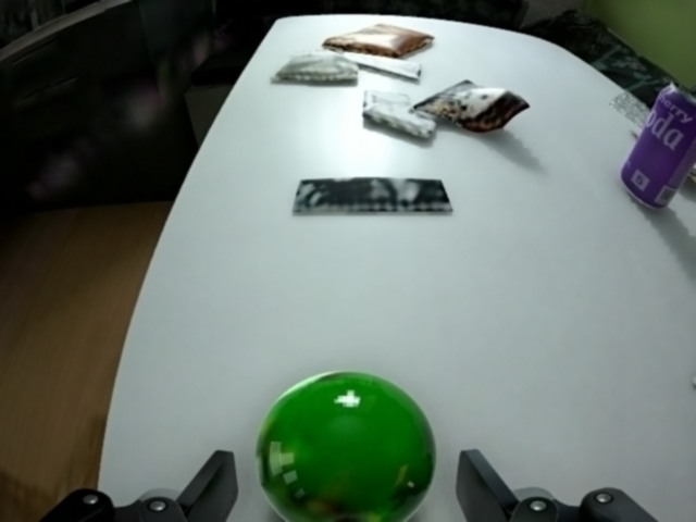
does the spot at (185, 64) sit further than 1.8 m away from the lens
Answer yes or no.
No.
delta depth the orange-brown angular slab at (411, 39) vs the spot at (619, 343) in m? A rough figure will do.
Around 0.33 m.
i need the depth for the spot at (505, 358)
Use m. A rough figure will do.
Around 0.16 m.
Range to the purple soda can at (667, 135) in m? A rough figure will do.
Around 0.20 m.
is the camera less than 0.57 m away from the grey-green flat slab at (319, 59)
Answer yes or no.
Yes.
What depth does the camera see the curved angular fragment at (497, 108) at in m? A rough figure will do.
Around 0.29 m.
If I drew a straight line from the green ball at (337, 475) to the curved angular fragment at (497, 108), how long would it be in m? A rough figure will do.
Around 0.33 m.
